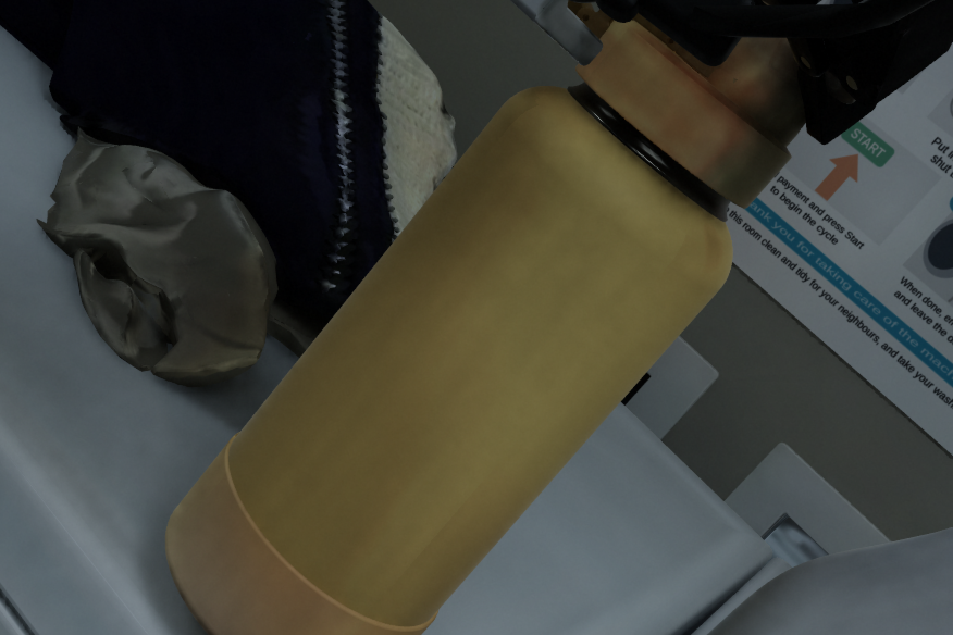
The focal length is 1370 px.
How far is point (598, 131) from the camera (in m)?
0.407
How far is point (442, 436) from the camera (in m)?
0.416
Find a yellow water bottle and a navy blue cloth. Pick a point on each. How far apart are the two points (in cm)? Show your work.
Yellow water bottle: at (324, 579), depth: about 43.1 cm
Navy blue cloth: at (153, 65), depth: about 76.4 cm
Difference across the image: about 23.3 cm
Depth difference = 76.4 - 43.1 = 33.3 cm
Straight-line distance = sqrt(difference across the image^2 + depth difference^2) = sqrt(23.3^2 + 33.3^2) = 40.6 cm
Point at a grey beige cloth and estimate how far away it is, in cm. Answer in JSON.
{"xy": [152, 274], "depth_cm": 63.6}
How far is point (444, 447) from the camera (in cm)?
41.7
